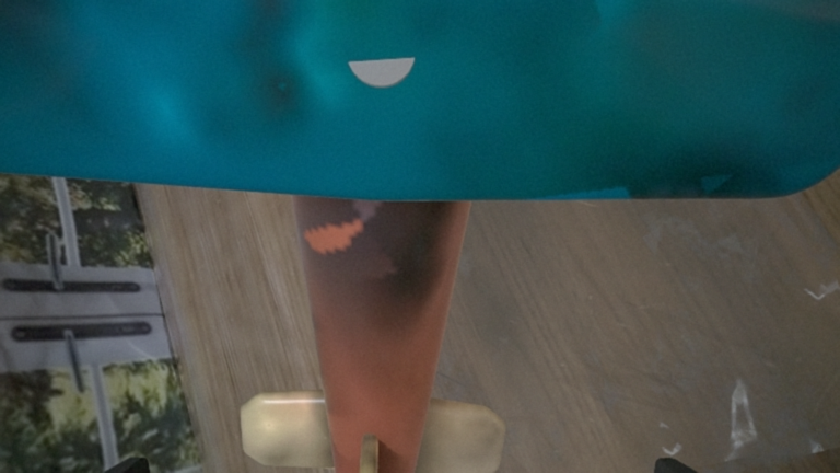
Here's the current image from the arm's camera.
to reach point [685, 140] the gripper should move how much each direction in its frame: right: 7.1 centimeters, up: 5.0 centimeters, forward: 6.3 centimeters
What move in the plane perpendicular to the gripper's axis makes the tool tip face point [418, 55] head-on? right: 0.3 centimeters, up: 7.1 centimeters
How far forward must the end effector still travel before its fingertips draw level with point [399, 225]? 7.7 centimeters
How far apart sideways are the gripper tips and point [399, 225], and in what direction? left: 0.2 centimeters
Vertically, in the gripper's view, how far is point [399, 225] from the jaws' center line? up: 2.3 centimeters
